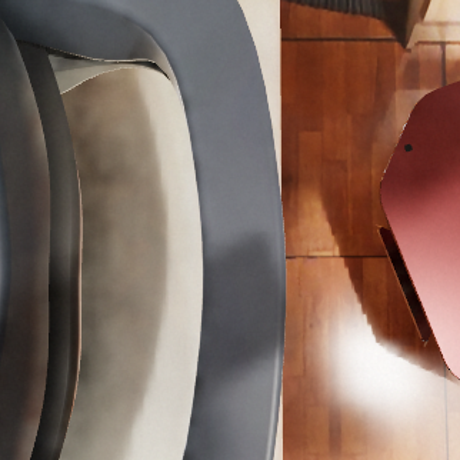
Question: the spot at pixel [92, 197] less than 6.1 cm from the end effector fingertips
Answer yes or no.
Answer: no

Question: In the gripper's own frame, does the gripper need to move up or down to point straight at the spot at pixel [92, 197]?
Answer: down

